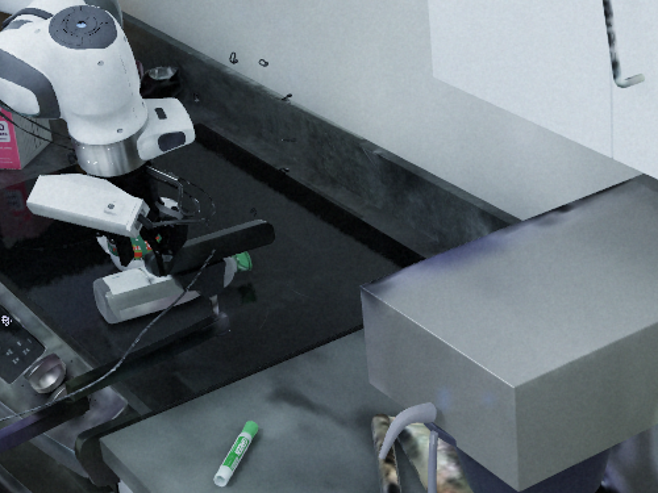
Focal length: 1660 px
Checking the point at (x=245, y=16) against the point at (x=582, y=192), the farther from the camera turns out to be the point at (x=245, y=16).
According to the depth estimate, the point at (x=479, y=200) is 8 ft from the camera.
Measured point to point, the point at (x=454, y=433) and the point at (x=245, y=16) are 5 ft apart.
